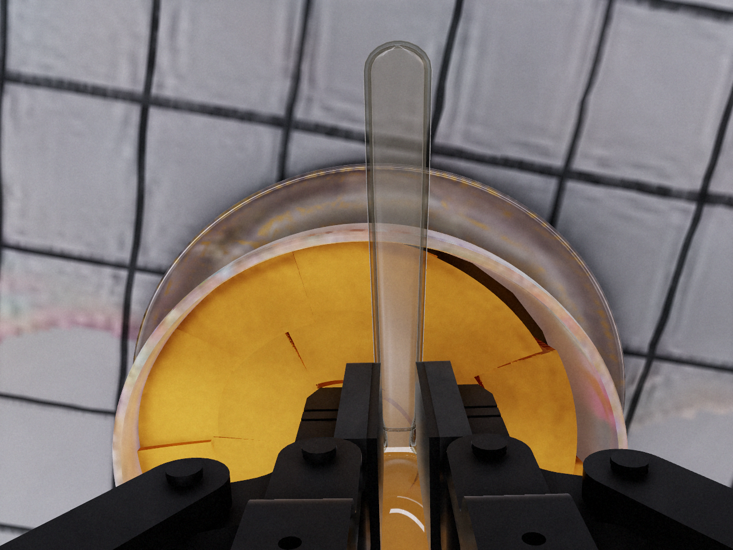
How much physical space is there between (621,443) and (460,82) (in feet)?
0.325

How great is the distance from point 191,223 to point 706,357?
0.154 metres

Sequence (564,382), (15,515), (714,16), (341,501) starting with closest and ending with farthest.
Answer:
1. (341,501)
2. (564,382)
3. (714,16)
4. (15,515)

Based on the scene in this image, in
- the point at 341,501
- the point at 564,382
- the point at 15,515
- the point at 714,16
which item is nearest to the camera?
the point at 341,501

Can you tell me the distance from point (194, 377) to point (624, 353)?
0.412 ft

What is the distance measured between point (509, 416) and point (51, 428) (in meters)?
0.143

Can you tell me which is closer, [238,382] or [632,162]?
[238,382]

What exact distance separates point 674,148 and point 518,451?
0.133 meters

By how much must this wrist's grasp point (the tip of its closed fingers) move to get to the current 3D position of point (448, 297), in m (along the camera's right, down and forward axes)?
(0.012, -0.023, 0.024)

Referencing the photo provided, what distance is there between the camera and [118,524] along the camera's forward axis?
97 millimetres

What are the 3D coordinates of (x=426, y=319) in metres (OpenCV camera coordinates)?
(0.013, 0.010, 0.179)

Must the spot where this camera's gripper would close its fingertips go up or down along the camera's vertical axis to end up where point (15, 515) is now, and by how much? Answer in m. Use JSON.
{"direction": "down", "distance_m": 0.049}

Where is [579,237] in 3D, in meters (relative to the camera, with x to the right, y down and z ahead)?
(0.060, -0.011, 0.223)

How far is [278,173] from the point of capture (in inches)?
8.58

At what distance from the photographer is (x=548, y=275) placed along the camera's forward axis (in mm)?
221

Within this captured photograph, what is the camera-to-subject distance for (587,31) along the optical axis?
0.673ft

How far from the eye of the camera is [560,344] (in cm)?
19.2

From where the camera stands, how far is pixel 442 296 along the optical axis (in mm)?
175

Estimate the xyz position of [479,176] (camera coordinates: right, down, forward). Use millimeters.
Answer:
(31, -27, 218)

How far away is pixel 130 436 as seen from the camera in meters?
0.183

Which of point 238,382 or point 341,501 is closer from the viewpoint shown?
point 341,501

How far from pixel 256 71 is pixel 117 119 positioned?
0.131ft

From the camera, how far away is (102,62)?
209mm

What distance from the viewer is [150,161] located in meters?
0.216

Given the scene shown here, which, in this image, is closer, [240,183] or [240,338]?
[240,338]

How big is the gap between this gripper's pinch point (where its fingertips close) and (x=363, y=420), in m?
0.026

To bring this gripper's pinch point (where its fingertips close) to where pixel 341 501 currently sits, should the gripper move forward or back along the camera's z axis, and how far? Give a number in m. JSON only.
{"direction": "back", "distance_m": 0.061}
